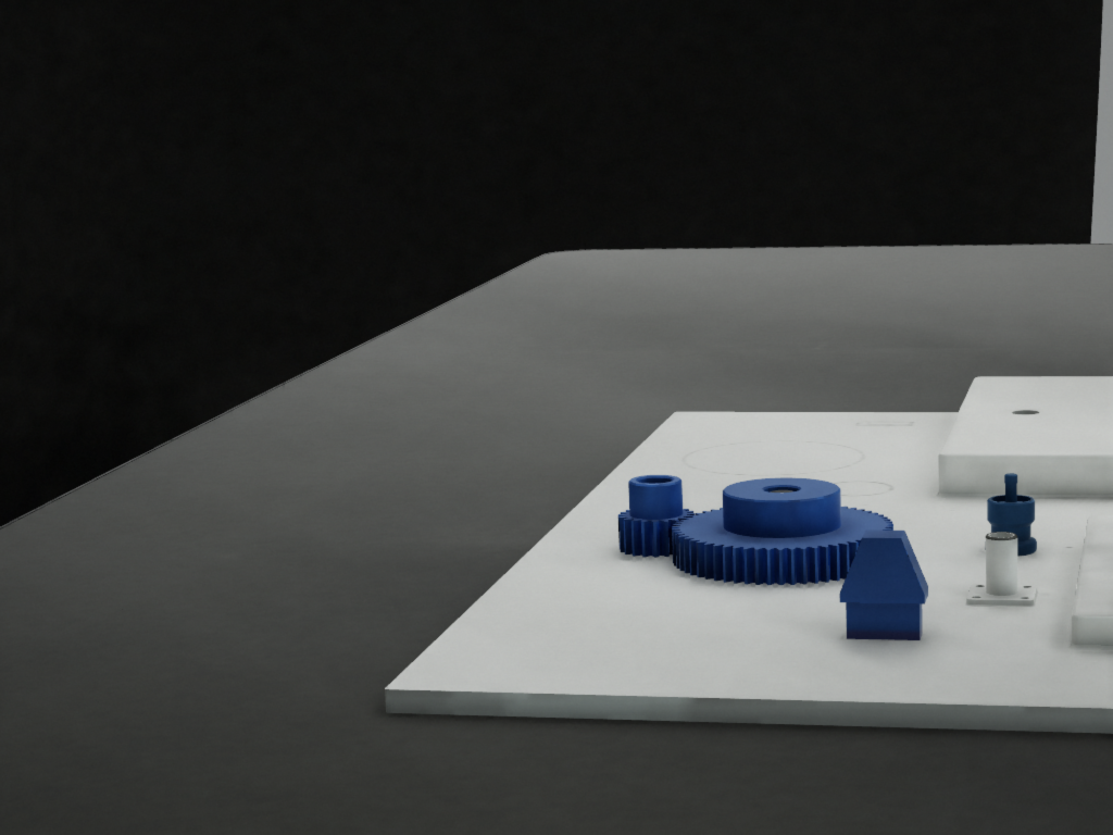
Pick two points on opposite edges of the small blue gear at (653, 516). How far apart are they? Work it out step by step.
Real span ≈ 2.2 cm
Edges: (618, 516), (693, 516)
Span in pixels = 693 - 618 = 75 px
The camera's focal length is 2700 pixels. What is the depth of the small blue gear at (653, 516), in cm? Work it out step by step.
Depth = focal length * real span / span in pixels = 2700 * 2.2 / 75 = 79.2 cm
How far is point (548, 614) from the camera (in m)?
0.71
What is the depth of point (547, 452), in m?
0.98
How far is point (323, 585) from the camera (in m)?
0.78
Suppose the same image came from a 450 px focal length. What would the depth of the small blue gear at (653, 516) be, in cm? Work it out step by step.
Depth = focal length * real span / span in pixels = 450 * 2.2 / 75 = 13.2 cm
